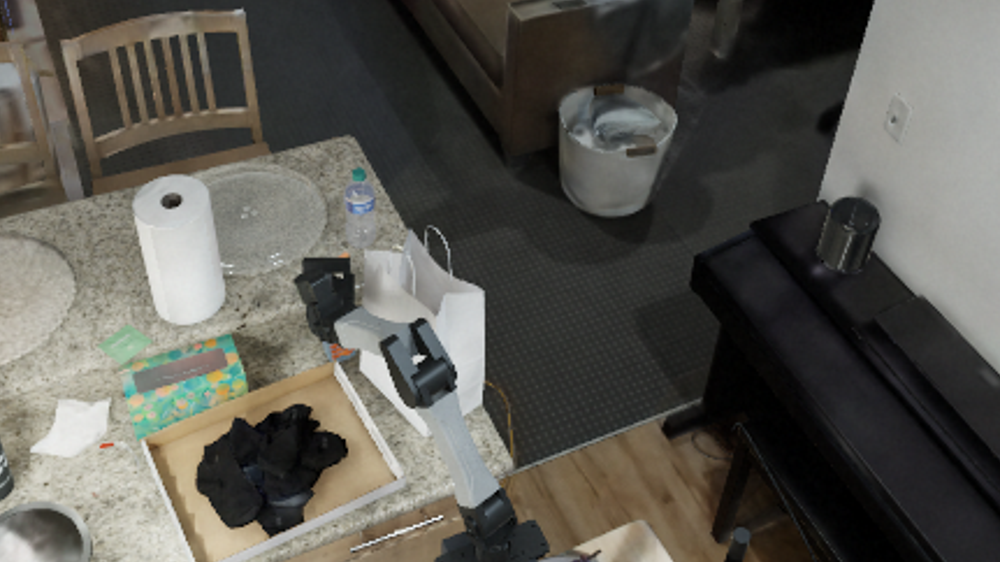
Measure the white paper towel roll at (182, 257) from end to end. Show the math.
True size ≈ 31.1 cm
Opposite edges: (166, 176), (195, 322)
Apparent size = sqrt((195 - 166)^2 + (322 - 176)^2) = 149 px
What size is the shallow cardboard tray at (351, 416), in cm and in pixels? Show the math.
True size ≈ 40.7 cm
Opposite edges: (169, 510), (370, 417)
Apparent size = sqrt((370 - 169)^2 + (510 - 417)^2) = 221 px
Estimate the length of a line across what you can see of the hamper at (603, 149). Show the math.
True size ≈ 38.3 cm
Opposite edges: (559, 149), (668, 149)
Apparent size = 668 - 559 = 109 px
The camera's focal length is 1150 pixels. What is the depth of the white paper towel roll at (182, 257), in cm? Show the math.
Depth = focal length * true size / apparent size = 1150 * 31.1 / 149 = 240.0 cm
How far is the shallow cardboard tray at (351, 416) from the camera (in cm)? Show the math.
Depth = focal length * true size / apparent size = 1150 * 40.7 / 221 = 211.8 cm
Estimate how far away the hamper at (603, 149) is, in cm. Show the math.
Depth = focal length * true size / apparent size = 1150 * 38.3 / 109 = 404.1 cm
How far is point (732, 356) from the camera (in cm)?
329.6
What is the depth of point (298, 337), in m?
2.49
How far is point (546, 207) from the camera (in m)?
4.15
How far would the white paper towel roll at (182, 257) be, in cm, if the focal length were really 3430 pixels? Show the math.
Depth = focal length * true size / apparent size = 3430 * 31.1 / 149 = 715.9 cm
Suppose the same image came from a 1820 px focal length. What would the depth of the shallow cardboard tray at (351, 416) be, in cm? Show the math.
Depth = focal length * true size / apparent size = 1820 * 40.7 / 221 = 335.2 cm
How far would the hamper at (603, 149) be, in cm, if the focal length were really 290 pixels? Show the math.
Depth = focal length * true size / apparent size = 290 * 38.3 / 109 = 101.9 cm
